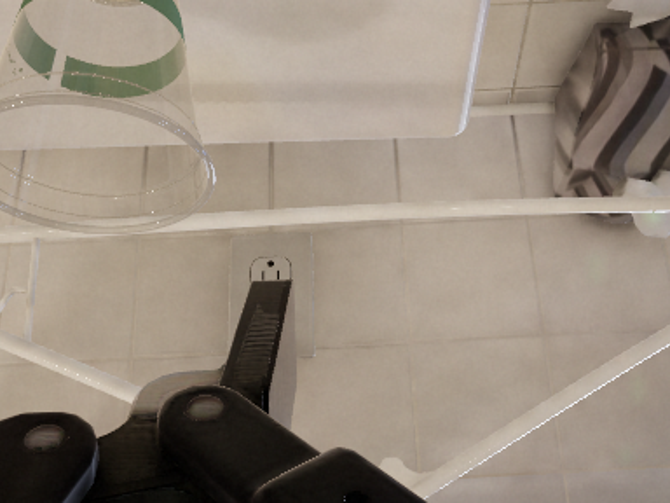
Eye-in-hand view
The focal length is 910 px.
What is the current distance between the fingertips and the clear cup at (105, 95)? ~19.0 cm
Report the horizontal and vertical correction that brings the gripper in line with the point at (435, 486). left by 0.4 cm and down by 15.9 cm
Please say if the white coat hanger at (281, 217) is on the left or right of the tool. left
how far ahead along the gripper direction is the point at (234, 34) ~29.0 cm
